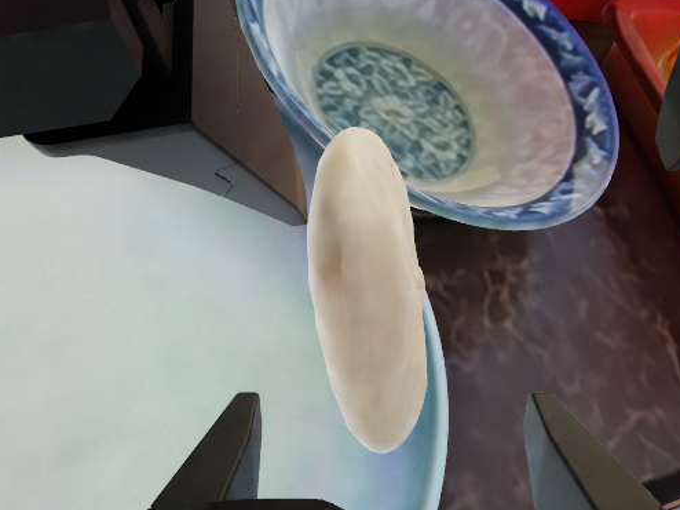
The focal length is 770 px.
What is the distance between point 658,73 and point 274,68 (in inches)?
9.15

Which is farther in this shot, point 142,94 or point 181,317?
point 181,317

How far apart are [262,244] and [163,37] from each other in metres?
0.170

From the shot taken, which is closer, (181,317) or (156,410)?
(156,410)

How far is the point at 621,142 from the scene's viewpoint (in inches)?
16.98

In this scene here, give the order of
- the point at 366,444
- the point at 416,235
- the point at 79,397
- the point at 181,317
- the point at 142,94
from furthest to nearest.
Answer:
the point at 416,235, the point at 181,317, the point at 79,397, the point at 366,444, the point at 142,94

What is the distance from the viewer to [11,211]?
25.9cm

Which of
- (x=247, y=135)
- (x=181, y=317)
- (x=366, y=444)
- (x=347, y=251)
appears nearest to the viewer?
(x=247, y=135)

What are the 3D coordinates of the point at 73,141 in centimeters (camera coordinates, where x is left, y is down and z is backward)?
(4.2, -1.8, -12.1)

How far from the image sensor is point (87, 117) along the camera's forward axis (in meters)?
0.115

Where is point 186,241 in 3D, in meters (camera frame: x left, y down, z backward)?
(0.056, -0.005, -0.279)

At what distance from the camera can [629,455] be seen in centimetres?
31.8

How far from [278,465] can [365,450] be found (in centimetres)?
3.0

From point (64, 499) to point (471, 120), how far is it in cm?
24.9

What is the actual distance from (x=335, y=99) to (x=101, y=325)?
151 millimetres

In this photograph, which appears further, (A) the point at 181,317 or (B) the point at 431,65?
(B) the point at 431,65

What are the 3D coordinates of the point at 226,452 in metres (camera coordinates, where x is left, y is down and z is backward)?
(0.019, 0.033, -0.127)

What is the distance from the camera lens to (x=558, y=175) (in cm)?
32.7

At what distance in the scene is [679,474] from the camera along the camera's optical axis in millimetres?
324

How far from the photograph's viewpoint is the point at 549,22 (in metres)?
0.372

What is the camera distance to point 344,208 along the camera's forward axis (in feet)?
0.615

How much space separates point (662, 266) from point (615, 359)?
0.242 feet

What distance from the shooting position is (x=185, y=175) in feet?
0.465
